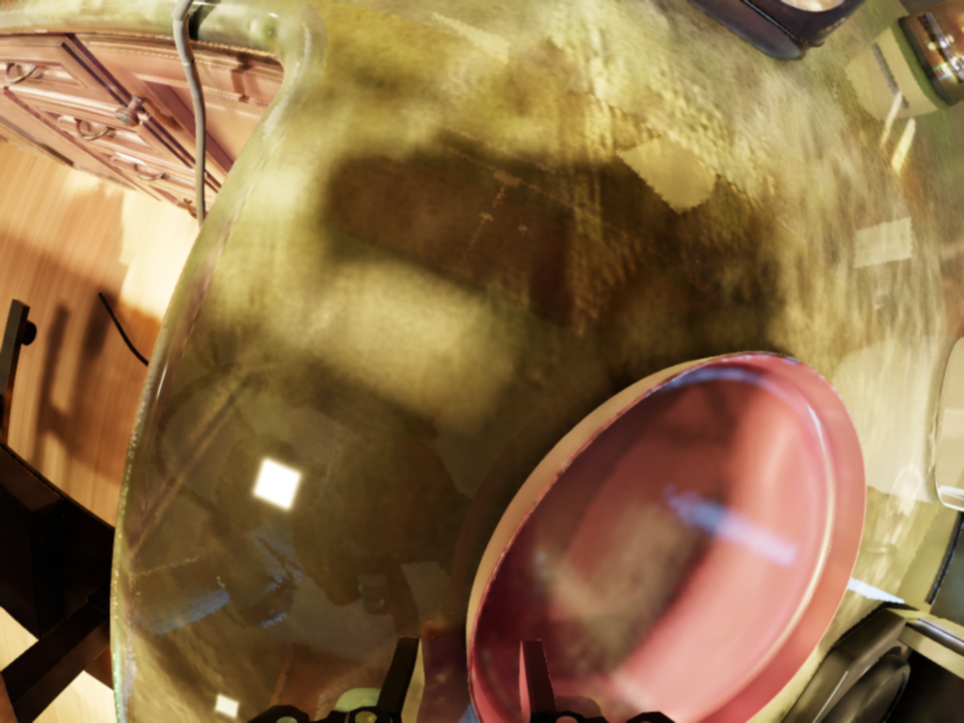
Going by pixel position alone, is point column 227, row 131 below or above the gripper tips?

above

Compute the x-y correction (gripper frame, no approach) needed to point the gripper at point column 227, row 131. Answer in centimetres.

22.9 cm to the left; 31.5 cm up

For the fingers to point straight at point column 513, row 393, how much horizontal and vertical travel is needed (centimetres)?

1.4 cm to the right; 9.0 cm up

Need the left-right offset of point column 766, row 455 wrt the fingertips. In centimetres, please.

12.1 cm to the right

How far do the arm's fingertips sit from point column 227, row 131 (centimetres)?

42.7 cm

